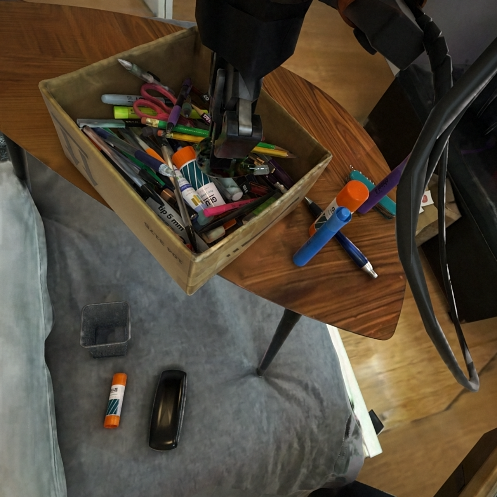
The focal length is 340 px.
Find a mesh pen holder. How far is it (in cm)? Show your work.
Position in the image: (103, 344)
Edges: (80, 330), (130, 329)
Size in pixels = sqrt((130 - 80)^2 + (330 - 329)^2) = 50 px
Actual size ≈ 9.9 cm
Depth = focal length * actual size / size in pixels = 340 * 9.9 / 50 = 67.3 cm
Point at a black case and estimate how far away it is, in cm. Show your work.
Position in the image: (169, 388)
Edges: (153, 407), (183, 412)
Size in pixels = sqrt((183 - 153)^2 + (412 - 407)^2) = 30 px
Actual size ≈ 6.5 cm
Depth = focal length * actual size / size in pixels = 340 * 6.5 / 30 = 73.7 cm
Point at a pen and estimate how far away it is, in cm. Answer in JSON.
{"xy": [92, 136], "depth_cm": 36.4}
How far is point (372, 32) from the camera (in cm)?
20.2
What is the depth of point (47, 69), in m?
0.458
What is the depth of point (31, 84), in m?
0.442
